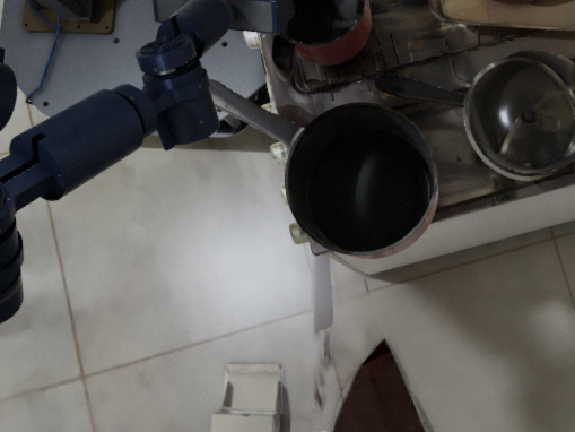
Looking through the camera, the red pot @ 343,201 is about 1.4 m away.
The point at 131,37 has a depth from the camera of 2.0 m.
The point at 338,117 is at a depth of 1.3 m.
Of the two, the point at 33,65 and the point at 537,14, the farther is the point at 33,65.
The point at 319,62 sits 1.5 m from the camera.
